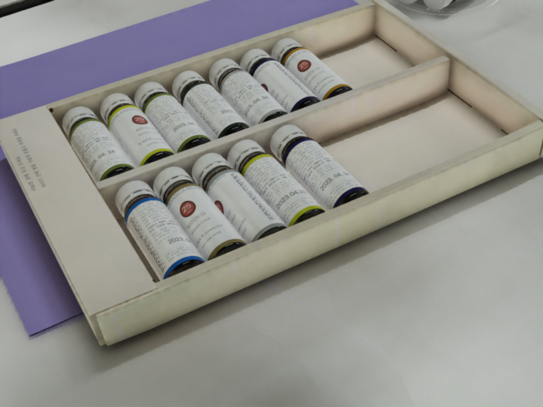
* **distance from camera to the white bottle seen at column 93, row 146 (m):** 0.477
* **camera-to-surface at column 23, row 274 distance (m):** 0.436
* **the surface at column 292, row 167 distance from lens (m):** 0.465
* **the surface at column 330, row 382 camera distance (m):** 0.375
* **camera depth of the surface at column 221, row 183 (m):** 0.445
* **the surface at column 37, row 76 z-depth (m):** 0.586
